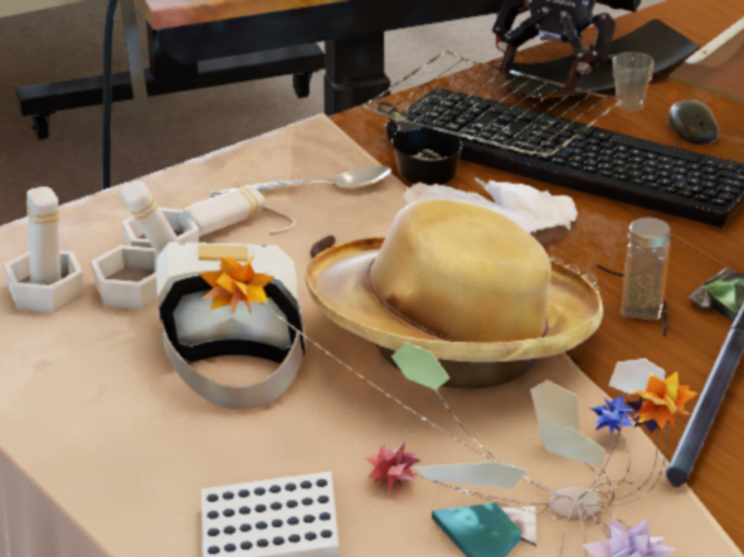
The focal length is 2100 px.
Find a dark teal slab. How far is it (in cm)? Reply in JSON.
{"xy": [469, 530], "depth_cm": 194.6}
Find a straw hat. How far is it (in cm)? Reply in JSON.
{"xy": [396, 294], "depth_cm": 212.6}
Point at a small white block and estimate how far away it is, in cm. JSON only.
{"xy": [266, 514], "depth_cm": 194.2}
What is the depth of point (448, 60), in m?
4.485
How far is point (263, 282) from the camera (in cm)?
208.7
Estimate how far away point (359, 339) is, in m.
2.221
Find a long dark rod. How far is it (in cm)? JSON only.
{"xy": [695, 441], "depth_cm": 203.7}
